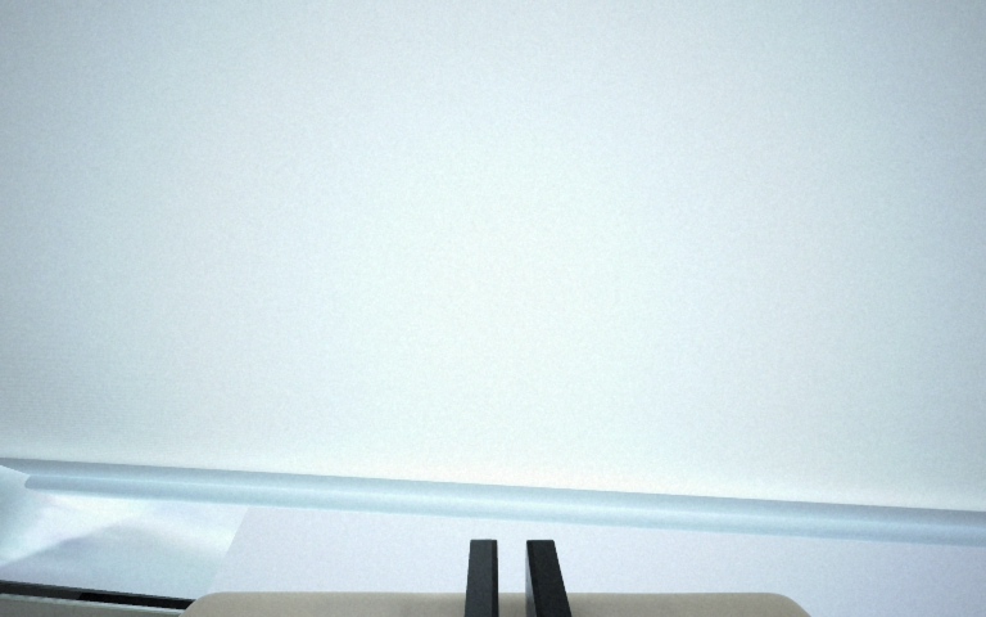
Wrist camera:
**Question:** Distance from the end of the fingers to the point at [588, 594], please.
**Answer:** roughly 0.041 meters

**Question:** Could you estimate how far the point at [723, 608] is from the camera?
**Answer:** roughly 0.104 meters

**Question:** How much farther forward along the tool axis is the point at [620, 600] than the fingertips?
**Answer:** roughly 0.017 meters

**Question:** What move in the plane at right angles to the fingers makes the tool tip face the point at [723, 608] head-on?
**Answer:** right: 0.064 meters and down: 0.025 meters

**Question:** If I want the fingers aimed exactly at the point at [620, 600], how do I shift them without going forward?
**Answer:** right: 0.034 meters and down: 0.024 meters

